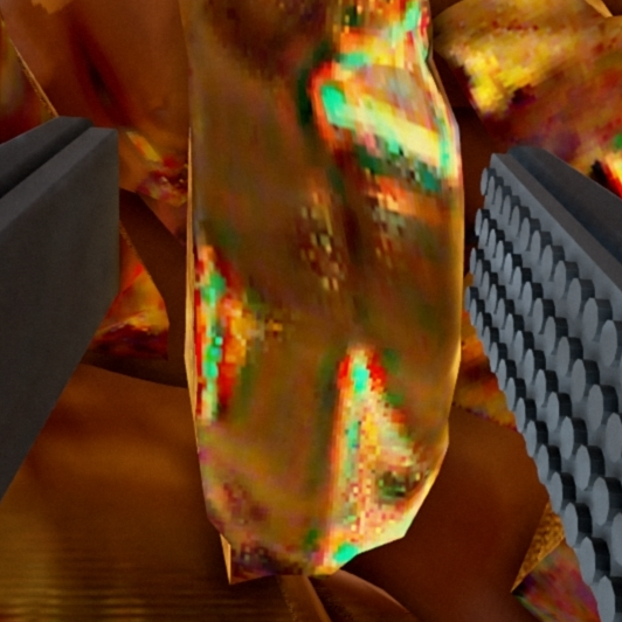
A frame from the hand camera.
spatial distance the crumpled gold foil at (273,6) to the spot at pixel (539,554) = 9.0 cm
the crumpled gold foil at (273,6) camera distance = 10.9 cm
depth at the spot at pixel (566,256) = 7.2 cm
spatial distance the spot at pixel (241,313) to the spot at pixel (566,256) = 4.1 cm
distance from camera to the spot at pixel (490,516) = 15.8 cm
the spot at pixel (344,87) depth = 11.5 cm
